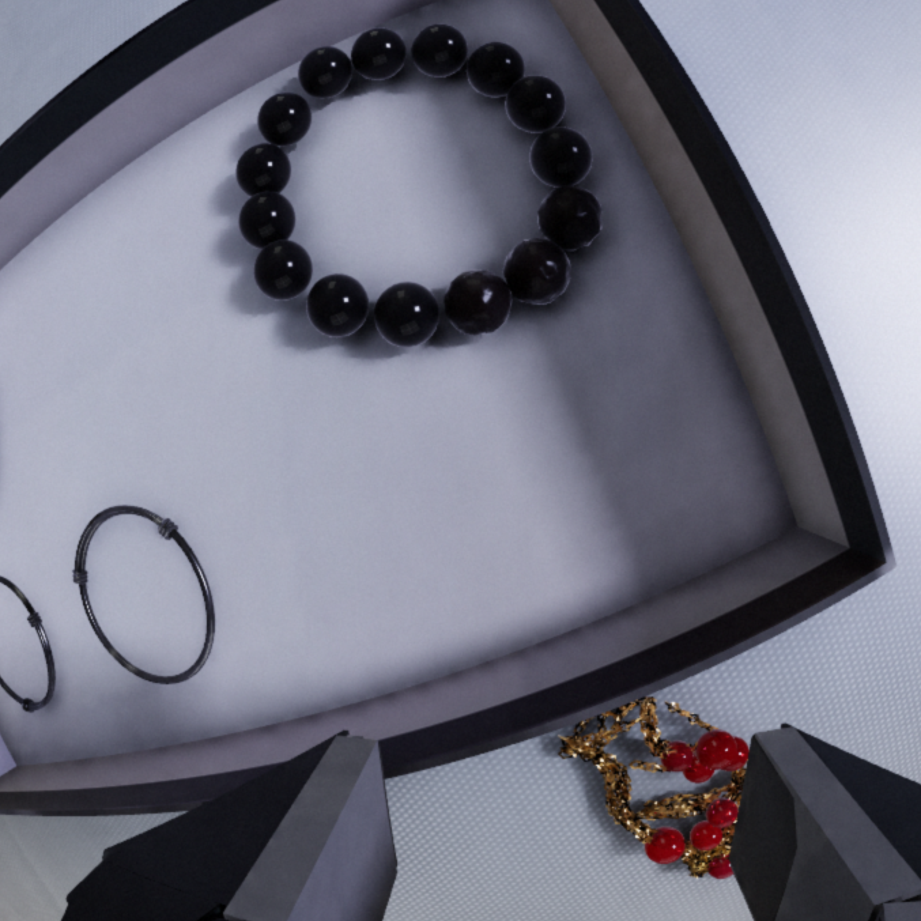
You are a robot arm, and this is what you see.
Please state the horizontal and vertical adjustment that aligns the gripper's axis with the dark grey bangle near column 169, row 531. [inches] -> The sideways and vertical offset from the gripper's axis to the dark grey bangle near column 169, row 531 is 4.0 inches to the left and 1.1 inches up.
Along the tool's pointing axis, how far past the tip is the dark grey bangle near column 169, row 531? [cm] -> Approximately 5.7 centimeters.
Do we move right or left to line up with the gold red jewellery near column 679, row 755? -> I'd say right.
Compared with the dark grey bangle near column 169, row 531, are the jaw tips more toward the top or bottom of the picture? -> The jaw tips are nearer the bottom of the picture than the dark grey bangle near column 169, row 531.
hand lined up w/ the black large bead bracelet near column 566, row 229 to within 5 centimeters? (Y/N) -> N
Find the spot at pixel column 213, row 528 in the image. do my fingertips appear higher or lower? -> The fingertips are lower in the image.
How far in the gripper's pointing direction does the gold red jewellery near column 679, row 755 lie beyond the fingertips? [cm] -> Looks like 5.3 centimeters.
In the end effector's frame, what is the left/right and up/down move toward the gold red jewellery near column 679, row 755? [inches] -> It's 1.2 inches to the right and 1.1 inches down.
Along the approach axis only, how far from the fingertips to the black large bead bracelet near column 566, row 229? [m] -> About 0.048 meters, forward only.
